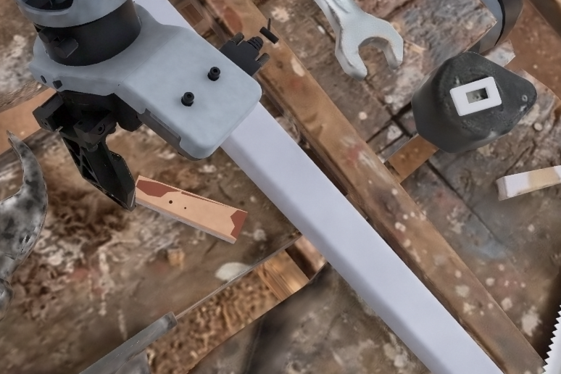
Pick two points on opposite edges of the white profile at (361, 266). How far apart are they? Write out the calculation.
Physical span ≈ 3.8 cm
Edge pixels: (346, 281), (386, 244)
Span in the image = √((386 - 346)² + (281 - 244)²) = 54 px
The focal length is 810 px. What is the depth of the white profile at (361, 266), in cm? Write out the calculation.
Distance from the camera = focal length × physical span / span in the image = 810 × 3.8 / 54 = 57.0 cm
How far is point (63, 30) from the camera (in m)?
0.390
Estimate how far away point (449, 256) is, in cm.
57.0
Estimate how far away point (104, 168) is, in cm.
44.7
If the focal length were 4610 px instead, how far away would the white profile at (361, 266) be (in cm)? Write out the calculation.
Distance from the camera = focal length × physical span / span in the image = 4610 × 3.8 / 54 = 324.4 cm
